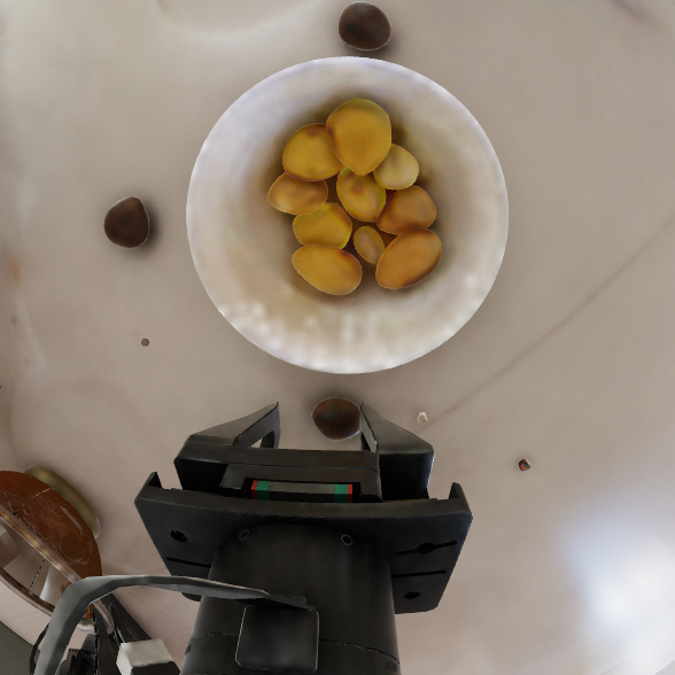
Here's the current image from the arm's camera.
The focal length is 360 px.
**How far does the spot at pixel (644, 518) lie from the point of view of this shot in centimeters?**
27.2

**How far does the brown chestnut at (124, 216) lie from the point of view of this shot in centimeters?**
15.5

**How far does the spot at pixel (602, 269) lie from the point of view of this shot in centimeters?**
18.2

